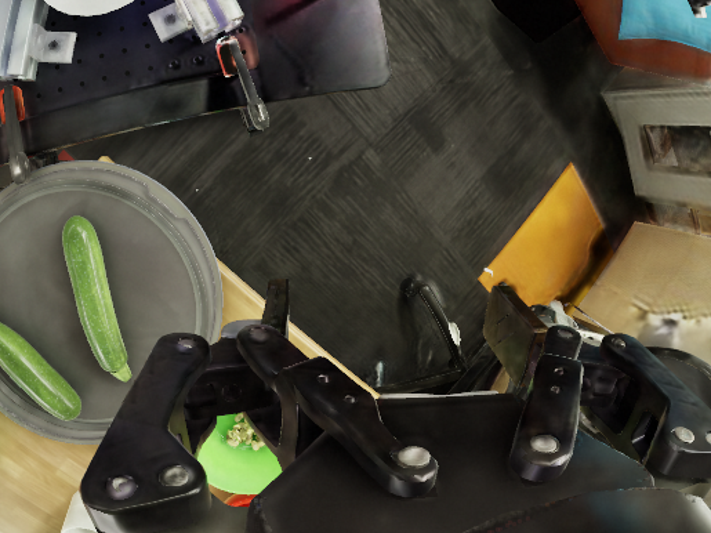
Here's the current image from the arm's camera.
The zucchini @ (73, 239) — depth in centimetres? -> The camera is separated from the zucchini @ (73, 239) by 38.8 centimetres.
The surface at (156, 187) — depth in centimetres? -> The camera is separated from the surface at (156, 187) by 43.2 centimetres.
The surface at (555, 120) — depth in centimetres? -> The camera is separated from the surface at (555, 120) by 155.2 centimetres.
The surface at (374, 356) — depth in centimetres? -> The camera is separated from the surface at (374, 356) by 148.6 centimetres.
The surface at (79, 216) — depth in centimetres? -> The camera is separated from the surface at (79, 216) by 40.2 centimetres.
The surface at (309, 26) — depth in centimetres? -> The camera is separated from the surface at (309, 26) by 45.7 centimetres.
